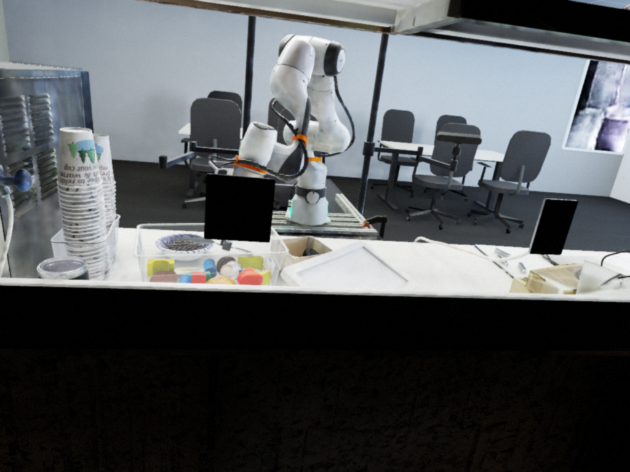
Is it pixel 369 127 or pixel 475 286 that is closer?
pixel 475 286

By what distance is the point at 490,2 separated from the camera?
0.704 meters

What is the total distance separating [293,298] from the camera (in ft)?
2.698

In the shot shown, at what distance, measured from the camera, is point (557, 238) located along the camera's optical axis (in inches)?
34.45

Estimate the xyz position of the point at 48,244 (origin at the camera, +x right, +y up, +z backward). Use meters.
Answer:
(-0.583, -0.020, -0.956)

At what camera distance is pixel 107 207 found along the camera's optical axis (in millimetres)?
1059

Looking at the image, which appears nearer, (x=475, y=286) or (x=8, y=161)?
(x=8, y=161)

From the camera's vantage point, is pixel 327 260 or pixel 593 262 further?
pixel 593 262

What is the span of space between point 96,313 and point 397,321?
0.562m

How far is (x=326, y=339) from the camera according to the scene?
2.837 feet

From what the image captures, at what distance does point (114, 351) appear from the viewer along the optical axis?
807 millimetres

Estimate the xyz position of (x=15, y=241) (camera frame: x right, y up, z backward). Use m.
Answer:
(-0.560, -0.010, -0.818)

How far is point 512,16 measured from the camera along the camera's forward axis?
2.350 feet

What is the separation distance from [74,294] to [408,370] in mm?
684

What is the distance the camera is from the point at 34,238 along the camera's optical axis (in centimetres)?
89.3

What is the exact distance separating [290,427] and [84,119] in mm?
933

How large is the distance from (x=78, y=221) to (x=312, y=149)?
90.9 cm

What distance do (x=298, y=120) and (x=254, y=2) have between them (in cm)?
42.2

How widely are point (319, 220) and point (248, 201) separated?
3.196ft

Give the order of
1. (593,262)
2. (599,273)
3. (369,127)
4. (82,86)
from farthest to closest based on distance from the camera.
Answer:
(369,127) → (593,262) → (82,86) → (599,273)

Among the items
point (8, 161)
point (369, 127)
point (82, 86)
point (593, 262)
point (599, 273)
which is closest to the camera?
point (8, 161)

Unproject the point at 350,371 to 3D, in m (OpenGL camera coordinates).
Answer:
(0.076, -0.291, -0.939)

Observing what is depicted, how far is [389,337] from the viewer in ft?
2.903
